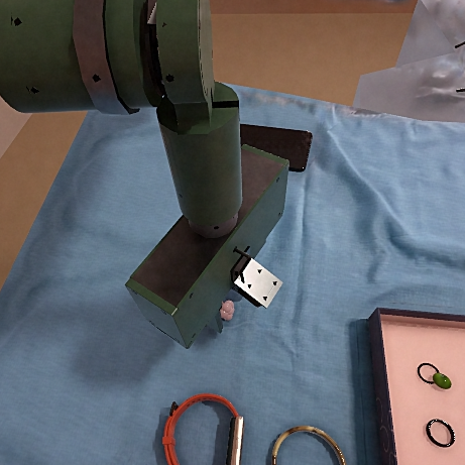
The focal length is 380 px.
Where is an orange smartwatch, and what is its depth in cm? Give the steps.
Pixel: (235, 433)
Edges: (164, 449), (243, 432)
Size in pixels = sqrt((243 - 164)^2 + (449 - 432)^2) = 81 px
True size: about 7.1 cm
Distance from the camera = focal length * true size / size in pixels = 380 * 7.1 / 81 = 33.3 cm
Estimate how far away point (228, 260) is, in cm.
28.3
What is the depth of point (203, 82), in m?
0.161
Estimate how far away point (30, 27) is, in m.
0.156
